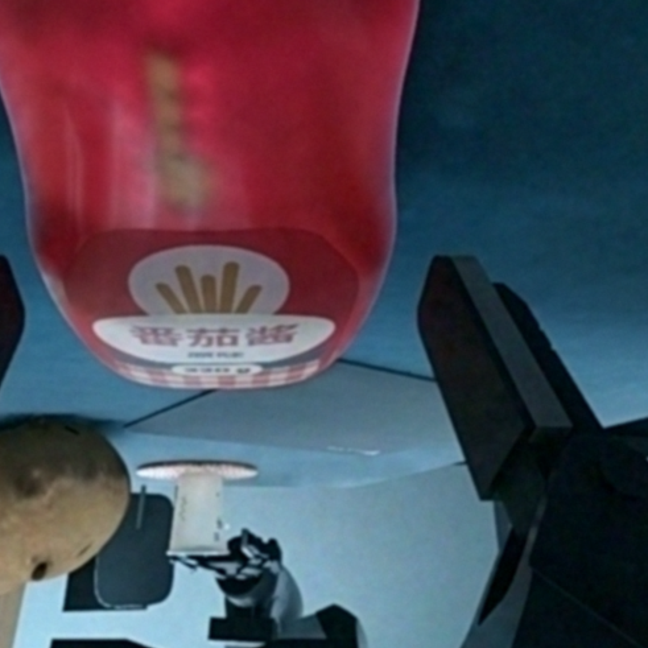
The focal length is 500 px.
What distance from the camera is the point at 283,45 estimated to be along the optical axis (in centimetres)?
4.2

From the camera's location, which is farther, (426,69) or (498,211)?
(498,211)

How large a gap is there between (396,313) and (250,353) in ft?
0.42

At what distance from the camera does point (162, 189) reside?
2.36 inches

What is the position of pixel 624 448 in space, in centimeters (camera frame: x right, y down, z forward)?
(3.7, 1.3, 8.0)

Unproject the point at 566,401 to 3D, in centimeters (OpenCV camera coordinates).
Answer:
(3.5, 0.9, 8.9)

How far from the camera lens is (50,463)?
366mm

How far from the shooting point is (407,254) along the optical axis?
0.596 feet

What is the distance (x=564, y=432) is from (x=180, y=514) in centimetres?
64.8

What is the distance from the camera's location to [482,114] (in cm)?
11.7

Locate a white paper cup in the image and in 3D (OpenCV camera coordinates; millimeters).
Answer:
(197, 535), at (-158, 226, 649)

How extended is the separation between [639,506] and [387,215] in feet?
0.16

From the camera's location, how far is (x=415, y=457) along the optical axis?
26.55 inches

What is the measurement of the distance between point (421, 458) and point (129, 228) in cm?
65.0

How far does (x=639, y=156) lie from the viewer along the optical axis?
0.14 m

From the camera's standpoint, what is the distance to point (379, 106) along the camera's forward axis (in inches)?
2.37
